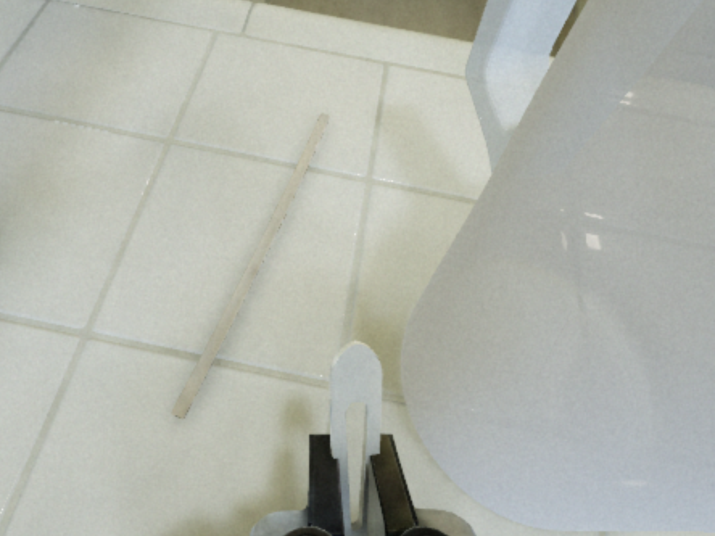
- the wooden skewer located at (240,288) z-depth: 0.24 m
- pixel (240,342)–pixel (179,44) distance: 0.20 m
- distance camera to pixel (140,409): 0.22 m
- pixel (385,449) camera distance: 0.14 m
